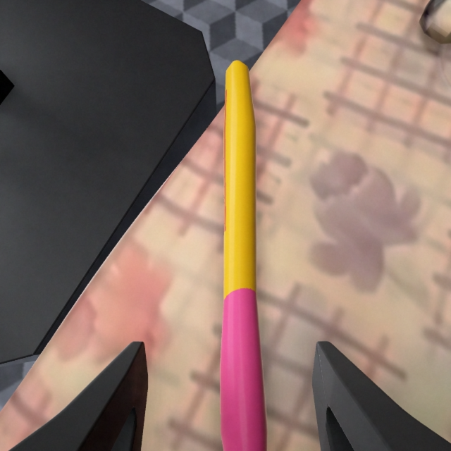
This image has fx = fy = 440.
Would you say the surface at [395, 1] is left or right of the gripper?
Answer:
Right
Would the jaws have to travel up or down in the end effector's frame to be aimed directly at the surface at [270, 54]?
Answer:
Up
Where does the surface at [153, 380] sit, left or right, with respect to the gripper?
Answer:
Left
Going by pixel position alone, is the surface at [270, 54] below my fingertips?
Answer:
No
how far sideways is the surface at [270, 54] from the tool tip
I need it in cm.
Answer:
1.4 cm to the right
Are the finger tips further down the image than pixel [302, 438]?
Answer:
No
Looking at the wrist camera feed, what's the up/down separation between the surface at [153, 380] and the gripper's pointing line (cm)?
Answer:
1.5 cm down
